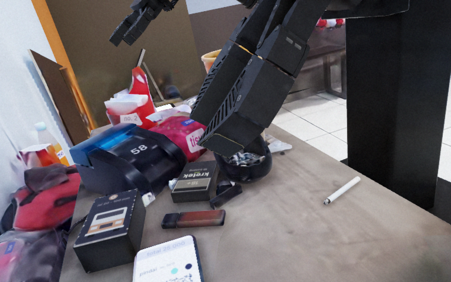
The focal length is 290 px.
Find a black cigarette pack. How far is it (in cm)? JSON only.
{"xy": [190, 180], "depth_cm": 43.7}
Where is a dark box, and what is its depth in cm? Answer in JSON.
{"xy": [92, 259], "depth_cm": 31.9}
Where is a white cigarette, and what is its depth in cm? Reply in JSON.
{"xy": [336, 194], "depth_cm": 36.3}
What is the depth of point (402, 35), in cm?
58.2
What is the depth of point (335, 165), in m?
0.43
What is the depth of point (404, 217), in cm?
31.6
